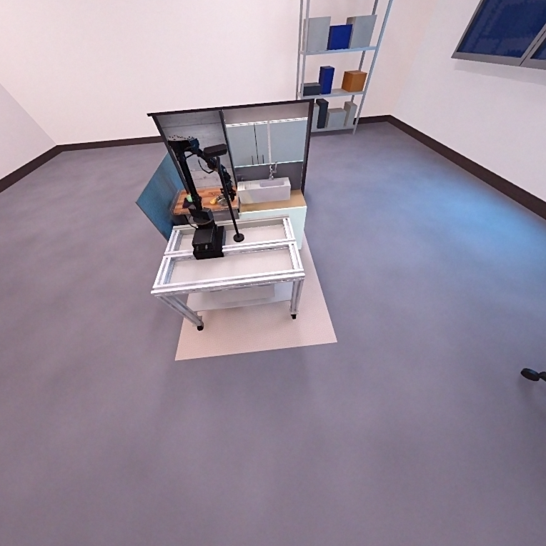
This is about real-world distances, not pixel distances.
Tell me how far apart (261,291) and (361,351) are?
0.702 m

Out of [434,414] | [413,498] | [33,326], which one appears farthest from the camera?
[33,326]

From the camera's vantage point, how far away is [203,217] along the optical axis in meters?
0.797

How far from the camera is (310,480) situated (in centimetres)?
72.9

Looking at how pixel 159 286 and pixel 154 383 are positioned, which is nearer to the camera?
pixel 159 286

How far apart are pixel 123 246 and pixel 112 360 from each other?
1.079 m

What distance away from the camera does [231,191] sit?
0.945 metres

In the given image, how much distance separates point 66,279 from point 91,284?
0.268 meters

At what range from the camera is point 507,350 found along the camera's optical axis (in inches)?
38.30

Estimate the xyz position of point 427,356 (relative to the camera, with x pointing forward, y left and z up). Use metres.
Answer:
(0.972, -0.896, -0.480)

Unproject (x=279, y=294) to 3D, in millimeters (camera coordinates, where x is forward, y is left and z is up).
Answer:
(1023, -39, -127)

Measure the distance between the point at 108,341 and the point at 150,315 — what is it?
0.273 meters

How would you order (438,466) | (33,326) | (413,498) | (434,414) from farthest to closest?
(33,326) → (434,414) → (438,466) → (413,498)

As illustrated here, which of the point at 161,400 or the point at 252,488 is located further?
the point at 161,400

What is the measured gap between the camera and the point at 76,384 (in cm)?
97.0

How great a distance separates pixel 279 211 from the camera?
3.647 ft

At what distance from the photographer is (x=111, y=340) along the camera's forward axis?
3.615 feet

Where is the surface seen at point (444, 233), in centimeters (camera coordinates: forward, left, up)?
(151.2, -154.9, 36.8)

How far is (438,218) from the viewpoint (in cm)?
162.6

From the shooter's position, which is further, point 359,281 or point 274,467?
point 359,281

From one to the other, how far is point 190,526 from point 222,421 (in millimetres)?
327

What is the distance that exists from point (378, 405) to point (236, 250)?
1.069 meters

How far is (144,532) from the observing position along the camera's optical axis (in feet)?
2.202
